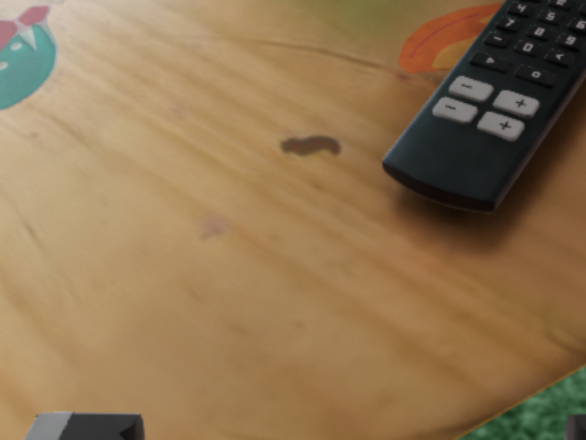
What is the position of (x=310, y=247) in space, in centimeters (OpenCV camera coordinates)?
(0.5, 0.8, 28.9)

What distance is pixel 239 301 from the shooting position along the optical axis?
280 millimetres

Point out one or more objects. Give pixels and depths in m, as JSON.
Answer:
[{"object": "black remote control", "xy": [556, 52], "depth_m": 0.303}]

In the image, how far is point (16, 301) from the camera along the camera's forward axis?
11.53 inches

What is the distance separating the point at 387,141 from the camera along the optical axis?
12.31 inches

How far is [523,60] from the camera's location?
11.98 inches

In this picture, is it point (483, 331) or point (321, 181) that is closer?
point (483, 331)

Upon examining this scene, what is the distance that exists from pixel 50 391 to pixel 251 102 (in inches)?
4.71

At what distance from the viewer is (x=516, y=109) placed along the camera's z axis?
290 mm

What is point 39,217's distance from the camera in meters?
0.315

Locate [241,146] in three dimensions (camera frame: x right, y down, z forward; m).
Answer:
(-0.016, -0.023, 0.321)

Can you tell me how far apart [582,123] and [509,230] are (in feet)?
0.159

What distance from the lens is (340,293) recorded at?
10.86 inches

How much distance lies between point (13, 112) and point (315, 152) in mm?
111

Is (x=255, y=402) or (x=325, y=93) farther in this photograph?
(x=325, y=93)

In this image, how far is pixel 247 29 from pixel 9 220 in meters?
0.110

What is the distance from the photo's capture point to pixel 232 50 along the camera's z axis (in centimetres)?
35.5
